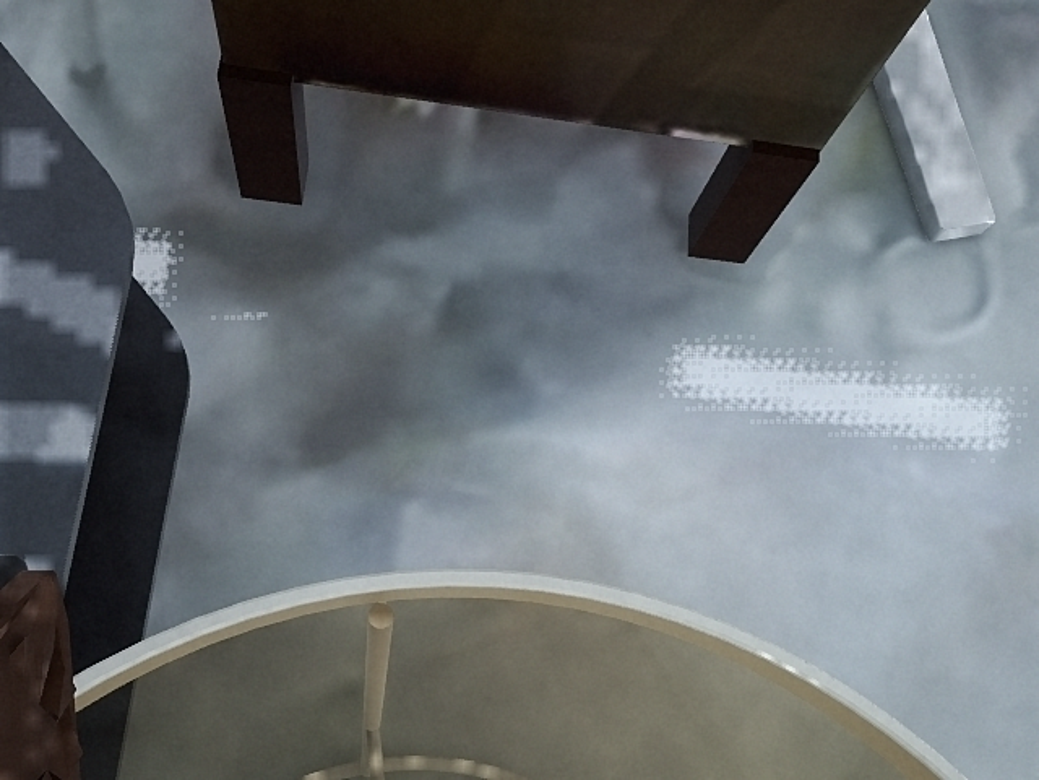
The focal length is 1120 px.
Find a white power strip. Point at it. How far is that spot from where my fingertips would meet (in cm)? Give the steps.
Where the fingertips would meet: pixel (593, 735), depth ≈ 7.9 cm
White power strip: pixel (940, 160), depth ≈ 110.2 cm
Forward = object depth - fingertip depth = 110.2 - 7.9 = 102.3 cm
Right of the fingertips ≈ 40.8 cm
Down from the fingertips ≈ -25.0 cm
Straight-line distance = sqrt(forward^2 + right^2 + down^2) = sqrt(102.3^2 + 40.8^2 + (-25.0)^2) = 112.9 cm
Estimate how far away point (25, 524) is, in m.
0.541
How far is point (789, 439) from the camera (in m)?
1.013
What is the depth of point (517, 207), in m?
1.054
